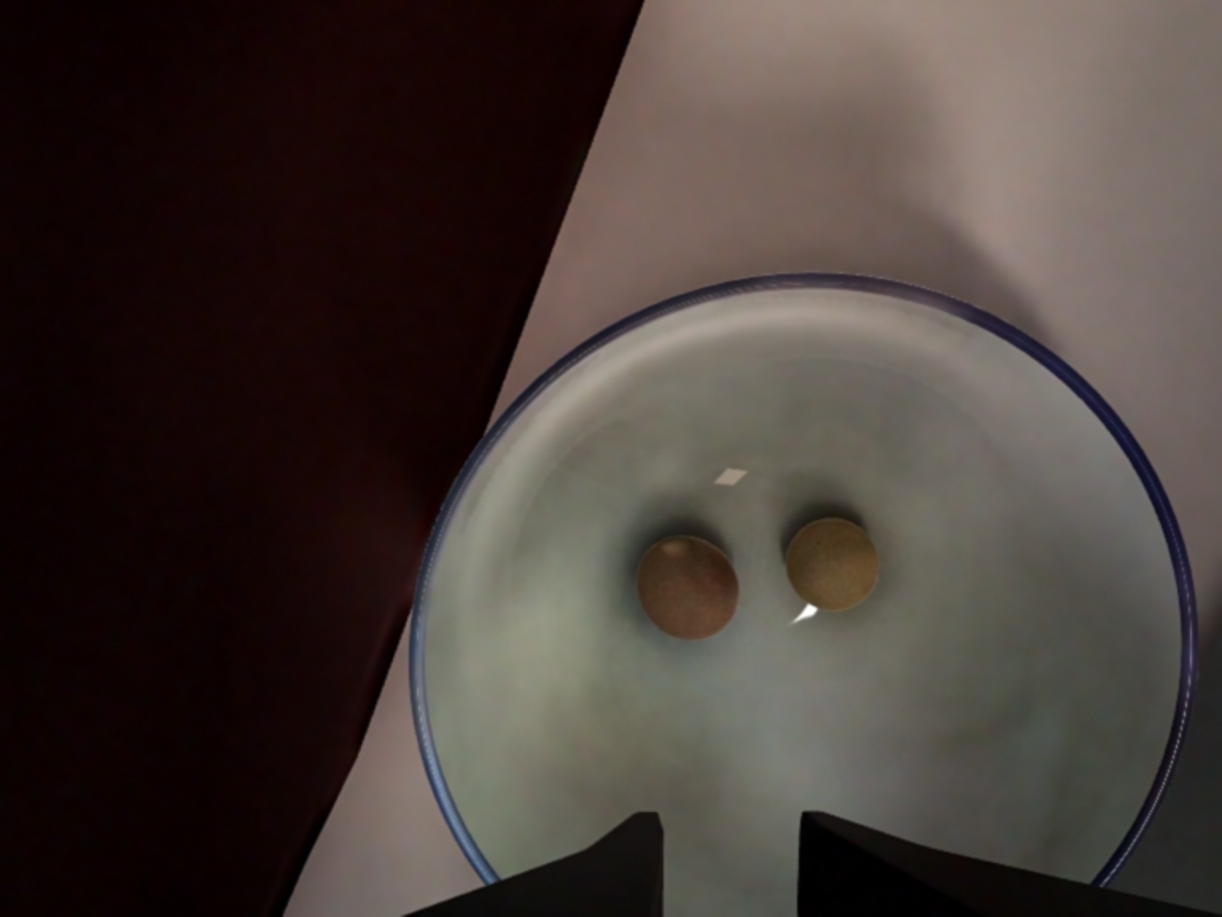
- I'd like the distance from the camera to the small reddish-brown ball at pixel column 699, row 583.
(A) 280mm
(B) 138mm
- A
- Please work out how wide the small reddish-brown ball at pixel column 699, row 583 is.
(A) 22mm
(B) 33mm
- A
